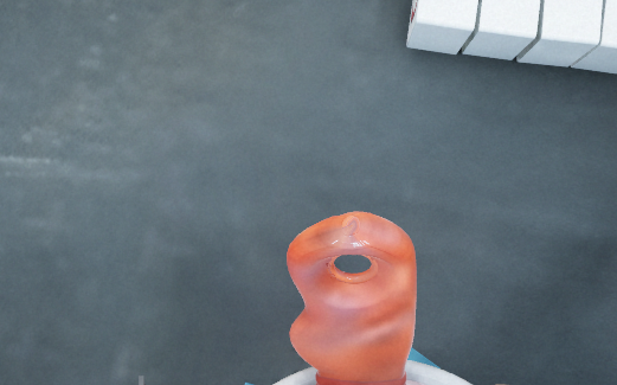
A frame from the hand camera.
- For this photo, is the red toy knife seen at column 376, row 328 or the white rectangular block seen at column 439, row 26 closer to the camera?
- the red toy knife
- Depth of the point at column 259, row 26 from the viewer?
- approx. 12.8 inches
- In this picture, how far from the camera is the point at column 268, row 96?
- approx. 12.7 inches
